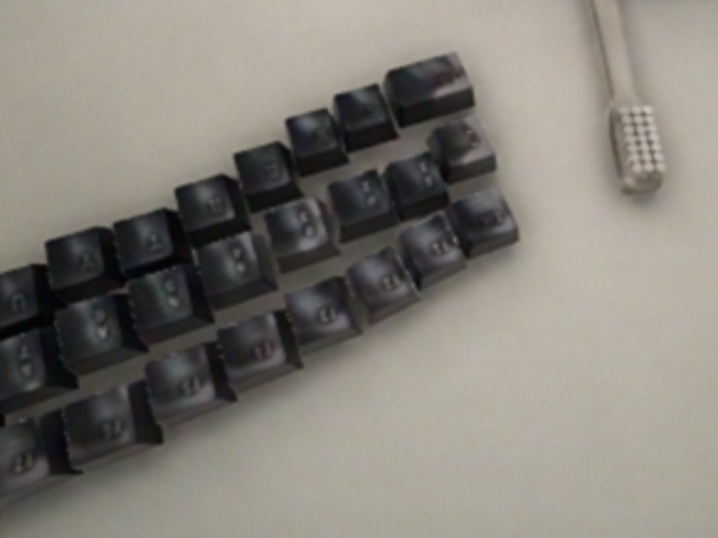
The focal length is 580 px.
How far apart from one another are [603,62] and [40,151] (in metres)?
0.19

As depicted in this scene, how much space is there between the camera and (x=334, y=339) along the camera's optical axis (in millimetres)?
170

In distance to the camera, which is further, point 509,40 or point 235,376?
point 509,40

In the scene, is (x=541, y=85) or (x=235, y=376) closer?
(x=235, y=376)

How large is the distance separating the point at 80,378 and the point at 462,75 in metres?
0.14

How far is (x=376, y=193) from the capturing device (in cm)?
17.7

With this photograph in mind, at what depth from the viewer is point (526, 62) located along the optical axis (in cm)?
19.7

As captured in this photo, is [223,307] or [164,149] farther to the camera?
[164,149]

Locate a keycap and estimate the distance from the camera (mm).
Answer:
(467,149), 179 mm

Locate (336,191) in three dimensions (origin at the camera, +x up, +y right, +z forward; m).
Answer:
(0.024, -0.004, 0.179)

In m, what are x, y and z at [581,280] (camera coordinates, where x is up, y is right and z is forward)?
(-0.003, 0.070, 0.172)

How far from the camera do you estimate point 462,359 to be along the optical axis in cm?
17.0

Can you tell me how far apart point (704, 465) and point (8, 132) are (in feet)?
0.77

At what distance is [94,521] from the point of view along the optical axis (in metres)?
0.17

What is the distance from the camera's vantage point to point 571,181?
0.18 metres

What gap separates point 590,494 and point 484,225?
80 mm

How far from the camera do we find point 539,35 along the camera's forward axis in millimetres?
200

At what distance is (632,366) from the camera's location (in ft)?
0.53
